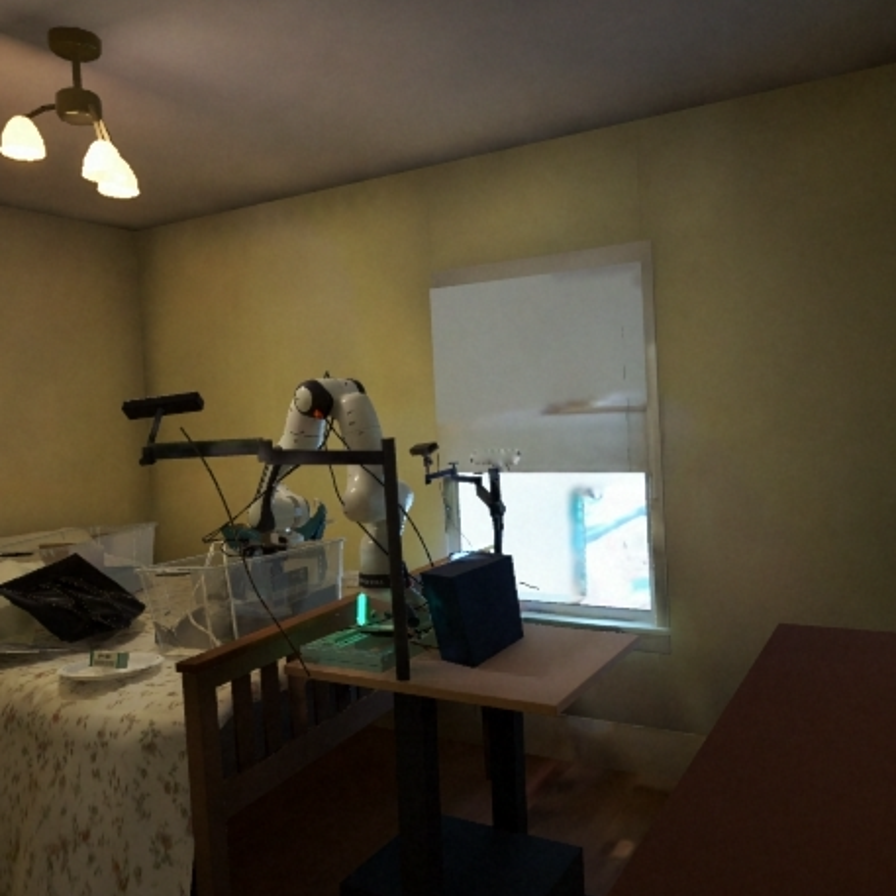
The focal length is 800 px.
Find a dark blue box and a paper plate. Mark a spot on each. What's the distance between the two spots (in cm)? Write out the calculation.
Dark blue box: at (487, 604), depth ≈ 199.1 cm
Paper plate: at (149, 659), depth ≈ 218.8 cm
Gap across the image ≈ 95.0 cm
Depth gap = 218.8 - 199.1 = 19.7 cm
Distance = √(gap across the image² + depth gap²) = √(95.0² + 19.7²) = 97.0 cm
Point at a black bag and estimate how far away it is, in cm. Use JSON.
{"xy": [104, 606], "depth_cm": 255.2}
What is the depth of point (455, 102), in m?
2.724
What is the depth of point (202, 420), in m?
4.136
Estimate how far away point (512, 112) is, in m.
2.841
